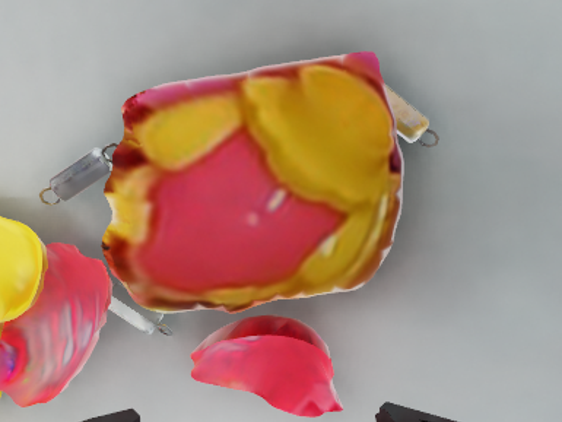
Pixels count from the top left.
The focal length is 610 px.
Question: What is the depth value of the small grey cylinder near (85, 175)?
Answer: 15.3 centimeters

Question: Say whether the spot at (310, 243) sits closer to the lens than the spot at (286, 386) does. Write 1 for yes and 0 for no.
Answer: 1

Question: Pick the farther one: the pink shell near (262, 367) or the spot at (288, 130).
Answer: the pink shell near (262, 367)

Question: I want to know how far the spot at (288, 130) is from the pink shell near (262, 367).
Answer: 6.9 centimeters

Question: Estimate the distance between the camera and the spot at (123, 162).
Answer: 14.3 centimeters

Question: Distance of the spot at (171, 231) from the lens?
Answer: 13.9 centimeters

